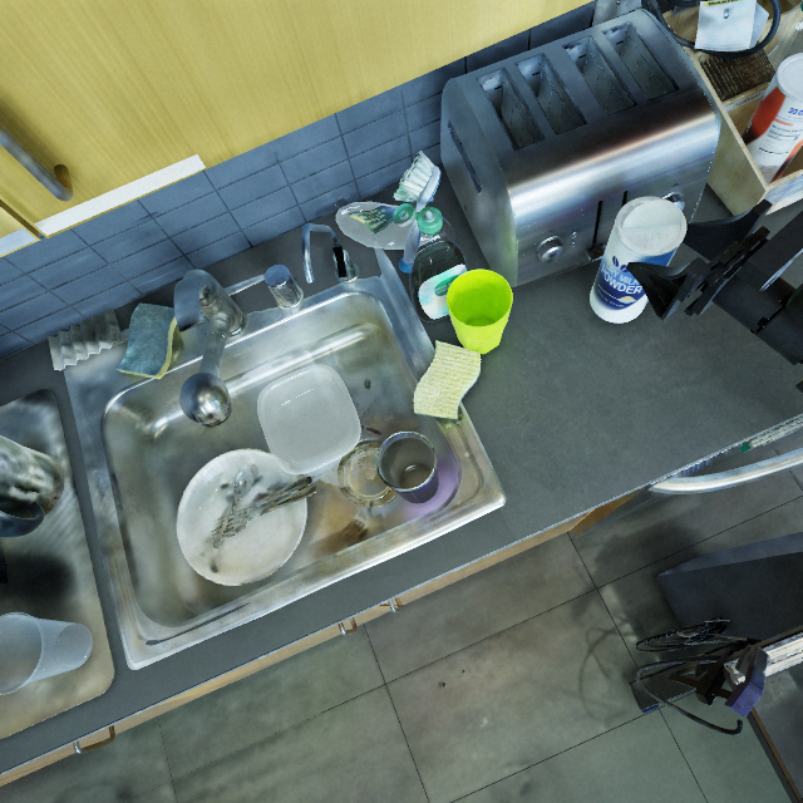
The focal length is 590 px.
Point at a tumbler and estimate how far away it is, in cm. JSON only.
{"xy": [418, 458], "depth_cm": 91.6}
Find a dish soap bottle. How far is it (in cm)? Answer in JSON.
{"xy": [428, 289], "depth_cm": 79.4}
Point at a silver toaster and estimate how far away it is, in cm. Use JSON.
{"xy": [567, 182], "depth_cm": 72.0}
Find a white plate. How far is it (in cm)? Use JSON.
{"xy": [286, 526], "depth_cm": 94.3}
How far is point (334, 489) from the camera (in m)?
0.963
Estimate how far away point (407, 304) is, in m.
0.904
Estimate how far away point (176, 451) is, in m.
1.021
